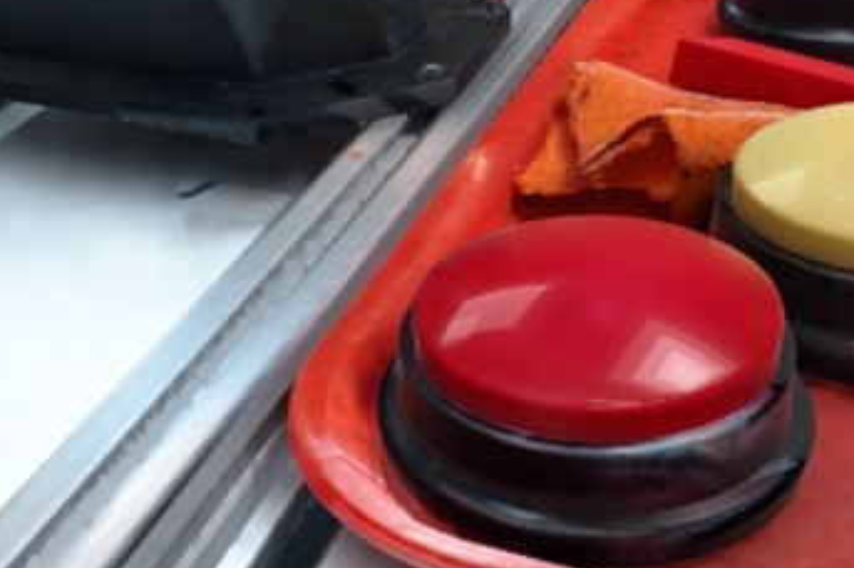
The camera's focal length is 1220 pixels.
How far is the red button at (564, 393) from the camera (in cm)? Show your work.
True size ≈ 8.7 cm
Edge pixels: (377, 393), (808, 393)
Apparent size = 808 - 377 = 431 px
Distance = focal length * true size / apparent size = 1220 * 8.7 / 431 = 24.6 cm
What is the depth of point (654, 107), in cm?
36.0
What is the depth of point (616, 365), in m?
0.22
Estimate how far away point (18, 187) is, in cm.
41.8
